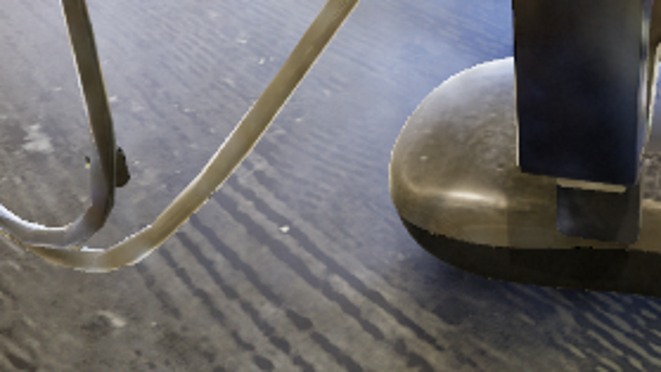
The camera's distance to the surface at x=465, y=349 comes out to 14.0 inches.
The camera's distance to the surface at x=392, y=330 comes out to 14.4 inches.
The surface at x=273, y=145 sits 17.5 inches from the camera.
